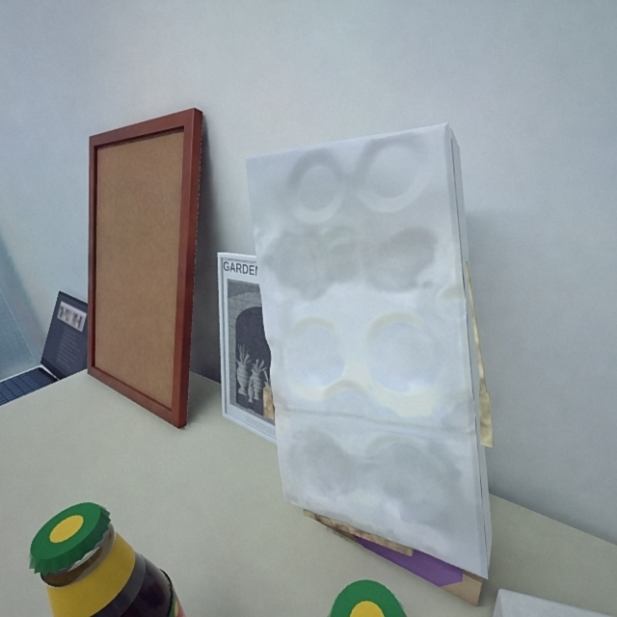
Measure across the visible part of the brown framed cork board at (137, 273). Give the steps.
Real size: about 41.9 cm
Edge pixels: (131, 401), (146, 120)
Apparent size = sqrt((146 - 131)^2 + (401 - 120)^2) = 281 px
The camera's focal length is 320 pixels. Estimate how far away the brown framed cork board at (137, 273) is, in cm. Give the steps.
Depth = focal length * real size / apparent size = 320 * 41.9 / 281 = 47.7 cm
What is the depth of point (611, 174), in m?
0.22
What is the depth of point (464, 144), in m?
0.26
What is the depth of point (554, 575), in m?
0.27
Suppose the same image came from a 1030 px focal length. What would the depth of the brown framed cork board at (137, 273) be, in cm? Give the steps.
Depth = focal length * real size / apparent size = 1030 * 41.9 / 281 = 153.6 cm
